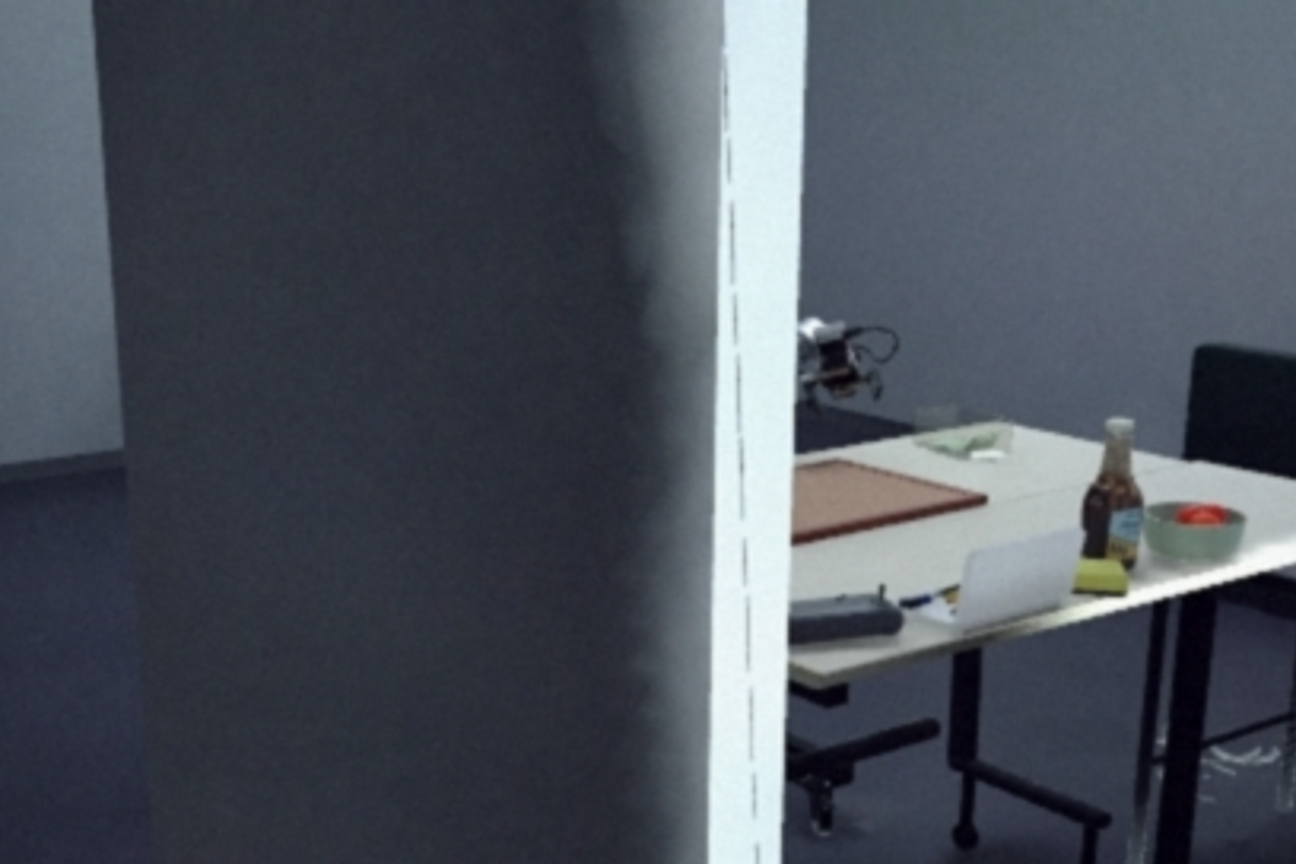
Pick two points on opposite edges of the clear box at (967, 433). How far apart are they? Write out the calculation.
Physical span ≈ 16.5 cm
Edge pixels: (911, 433), (1012, 433)
Apparent span = 1012 − 911 = 101 px
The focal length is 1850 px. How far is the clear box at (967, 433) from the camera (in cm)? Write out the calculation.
Distance = focal length × physical span ÷ apparent span = 1850 × 16.5 ÷ 101 = 302.2 cm
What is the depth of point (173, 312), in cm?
187.5
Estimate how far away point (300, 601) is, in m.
1.936
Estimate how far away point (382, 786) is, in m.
1.973
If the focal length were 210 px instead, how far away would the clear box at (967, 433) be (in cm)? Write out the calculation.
Distance = focal length × physical span ÷ apparent span = 210 × 16.5 ÷ 101 = 34.3 cm
